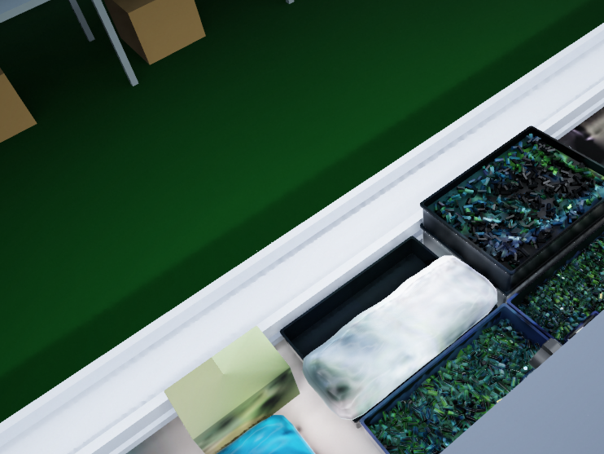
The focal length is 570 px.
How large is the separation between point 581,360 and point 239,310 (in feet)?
3.853

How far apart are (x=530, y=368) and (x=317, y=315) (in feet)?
1.535

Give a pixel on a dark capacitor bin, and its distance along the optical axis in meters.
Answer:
[583, 244], 1.289 meters

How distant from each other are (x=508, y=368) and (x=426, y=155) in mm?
639

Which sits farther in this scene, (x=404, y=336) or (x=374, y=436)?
(x=404, y=336)

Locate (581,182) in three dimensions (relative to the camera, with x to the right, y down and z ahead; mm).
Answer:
(644, -101, 1311)

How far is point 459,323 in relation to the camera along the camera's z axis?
116.1cm

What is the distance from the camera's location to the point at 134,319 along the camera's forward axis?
2.256 metres

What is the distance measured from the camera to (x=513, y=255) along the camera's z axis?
3.945 feet

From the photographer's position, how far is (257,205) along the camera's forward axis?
8.345 feet

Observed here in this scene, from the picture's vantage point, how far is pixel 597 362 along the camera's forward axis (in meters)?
0.240

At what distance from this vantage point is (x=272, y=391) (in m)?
1.154

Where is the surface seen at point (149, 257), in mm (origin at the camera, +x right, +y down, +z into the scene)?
(-658, 133, 2448)

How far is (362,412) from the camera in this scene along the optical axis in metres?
1.093

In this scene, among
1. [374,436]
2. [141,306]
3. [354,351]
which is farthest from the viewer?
[141,306]

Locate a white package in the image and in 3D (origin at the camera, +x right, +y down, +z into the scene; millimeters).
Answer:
(370, 351), at (137, 249, 1134)

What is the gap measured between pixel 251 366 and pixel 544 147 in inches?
34.43

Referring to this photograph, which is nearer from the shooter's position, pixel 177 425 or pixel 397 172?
pixel 177 425

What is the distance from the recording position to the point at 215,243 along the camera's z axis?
8.012 feet
